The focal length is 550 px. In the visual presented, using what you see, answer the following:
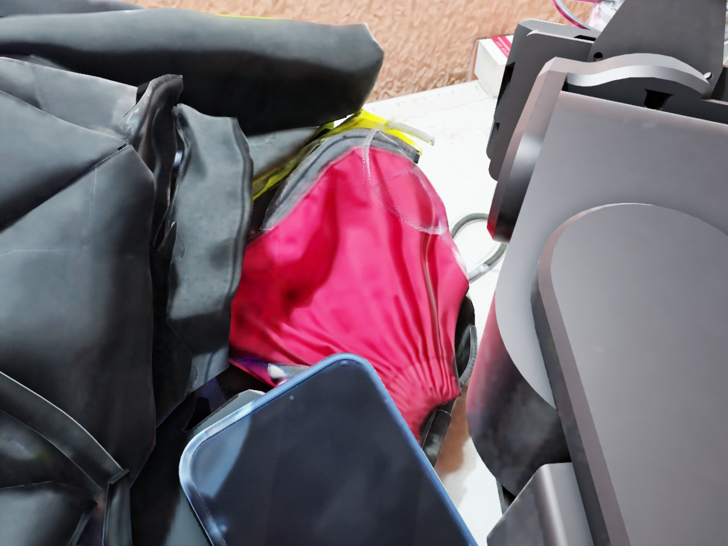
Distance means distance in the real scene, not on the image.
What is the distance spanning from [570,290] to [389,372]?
0.145 metres

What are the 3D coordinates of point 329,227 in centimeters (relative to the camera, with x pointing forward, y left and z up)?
(26.3, 1.7, 2.2)

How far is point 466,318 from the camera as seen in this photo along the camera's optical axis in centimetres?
27.9

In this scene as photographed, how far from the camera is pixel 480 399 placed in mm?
138

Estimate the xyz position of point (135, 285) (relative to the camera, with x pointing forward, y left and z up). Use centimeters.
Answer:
(17.6, 7.3, -0.4)

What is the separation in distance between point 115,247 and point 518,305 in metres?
0.124

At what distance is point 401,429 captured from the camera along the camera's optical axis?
21.7cm

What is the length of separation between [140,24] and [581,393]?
0.660 feet

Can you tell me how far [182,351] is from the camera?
0.661ft

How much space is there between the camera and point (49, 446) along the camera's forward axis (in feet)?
0.538

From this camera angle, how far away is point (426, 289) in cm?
25.6

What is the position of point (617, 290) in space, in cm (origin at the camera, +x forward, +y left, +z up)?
(10.2, -4.7, -0.3)

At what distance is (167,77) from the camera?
0.202 meters

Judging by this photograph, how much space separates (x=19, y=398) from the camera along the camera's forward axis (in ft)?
0.439

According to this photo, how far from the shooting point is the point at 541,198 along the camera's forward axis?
0.430 feet

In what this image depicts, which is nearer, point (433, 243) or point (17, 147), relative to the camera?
point (17, 147)

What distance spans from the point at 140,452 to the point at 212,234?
0.254ft

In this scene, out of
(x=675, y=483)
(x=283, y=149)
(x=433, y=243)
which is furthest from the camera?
(x=433, y=243)

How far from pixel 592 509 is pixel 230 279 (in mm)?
147

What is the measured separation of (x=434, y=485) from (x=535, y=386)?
126 millimetres

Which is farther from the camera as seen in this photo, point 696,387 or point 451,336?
point 451,336

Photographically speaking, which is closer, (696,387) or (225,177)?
(696,387)

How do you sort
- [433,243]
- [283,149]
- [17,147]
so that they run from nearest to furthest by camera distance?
[17,147], [283,149], [433,243]
